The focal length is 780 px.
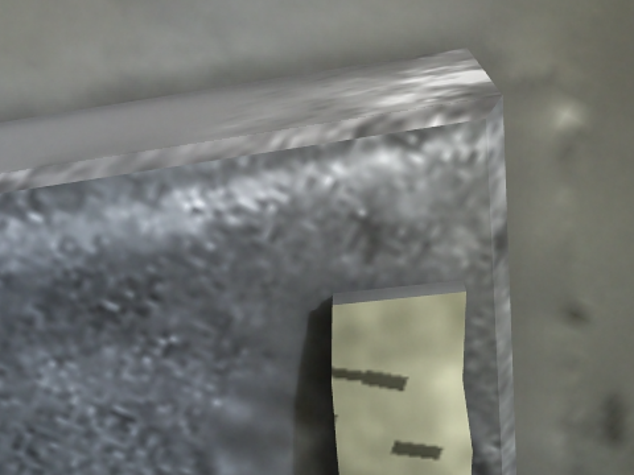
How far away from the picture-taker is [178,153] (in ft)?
0.292

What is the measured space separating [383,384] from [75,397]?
1.57 inches

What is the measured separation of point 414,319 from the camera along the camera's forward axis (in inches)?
3.55

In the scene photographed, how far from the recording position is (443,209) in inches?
3.48

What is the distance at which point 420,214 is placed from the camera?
0.291 ft

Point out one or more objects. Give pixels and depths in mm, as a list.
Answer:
- curled strip [390,335]: 91 mm

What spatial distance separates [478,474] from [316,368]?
27mm

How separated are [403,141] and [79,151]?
4.0 cm

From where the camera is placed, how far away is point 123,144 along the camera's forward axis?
95 millimetres

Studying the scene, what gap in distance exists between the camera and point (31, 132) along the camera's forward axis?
11.1 cm

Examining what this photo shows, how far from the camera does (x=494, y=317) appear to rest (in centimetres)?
9.3

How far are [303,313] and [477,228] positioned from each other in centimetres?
2.3

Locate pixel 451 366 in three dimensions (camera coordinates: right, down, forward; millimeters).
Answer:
(16, 15, 91)

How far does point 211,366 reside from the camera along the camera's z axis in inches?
3.86

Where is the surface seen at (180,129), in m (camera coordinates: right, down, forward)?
(-0.017, -0.013, 0.097)
